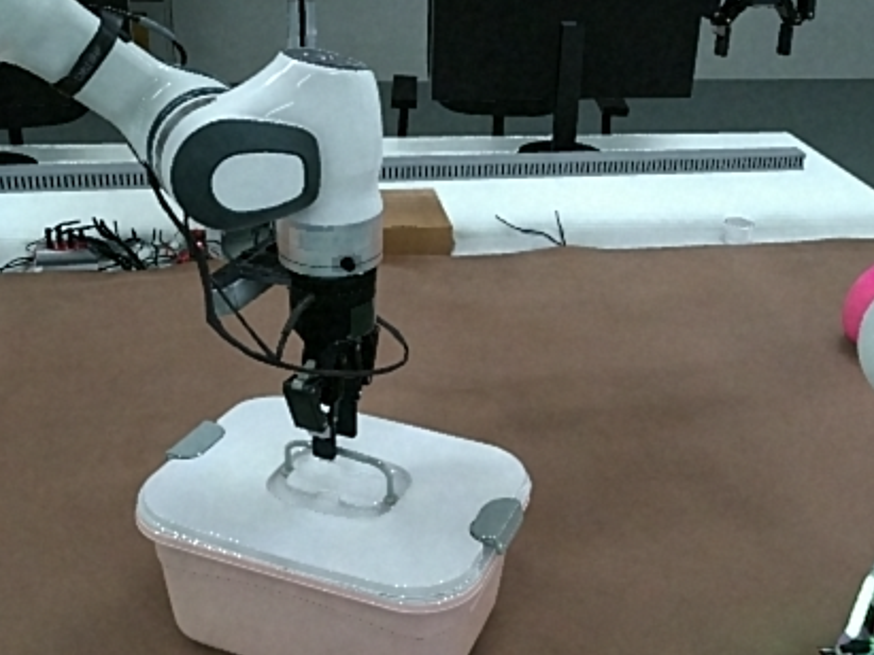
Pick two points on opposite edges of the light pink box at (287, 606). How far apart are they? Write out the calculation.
Real span: about 28.8 cm
Endpoints: (168, 591), (480, 631)
Apparent span = sqrt((480 - 168)^2 + (631 - 591)^2) = 315 px
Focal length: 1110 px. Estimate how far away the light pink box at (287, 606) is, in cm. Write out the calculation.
Distance = focal length * real span / apparent span = 1110 * 28.8 / 315 = 101.5 cm
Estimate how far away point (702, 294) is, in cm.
183.5
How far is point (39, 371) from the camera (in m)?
1.49
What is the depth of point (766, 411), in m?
1.50
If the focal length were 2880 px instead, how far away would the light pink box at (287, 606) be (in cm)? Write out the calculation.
Distance = focal length * real span / apparent span = 2880 * 28.8 / 315 = 263.3 cm
